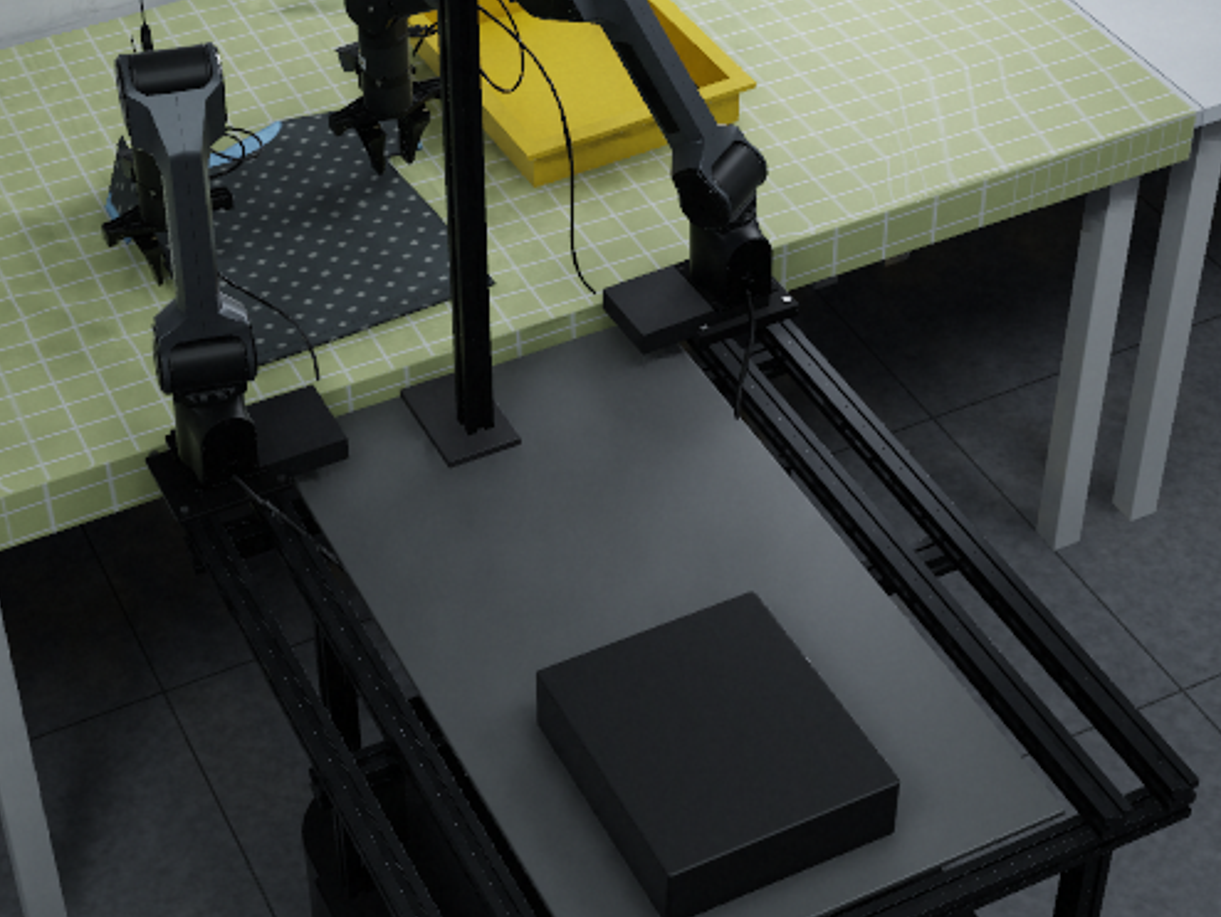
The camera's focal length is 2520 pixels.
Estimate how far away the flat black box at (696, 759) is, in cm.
225.2
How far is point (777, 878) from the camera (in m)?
2.185
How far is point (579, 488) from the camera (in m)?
2.580
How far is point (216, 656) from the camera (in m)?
3.380
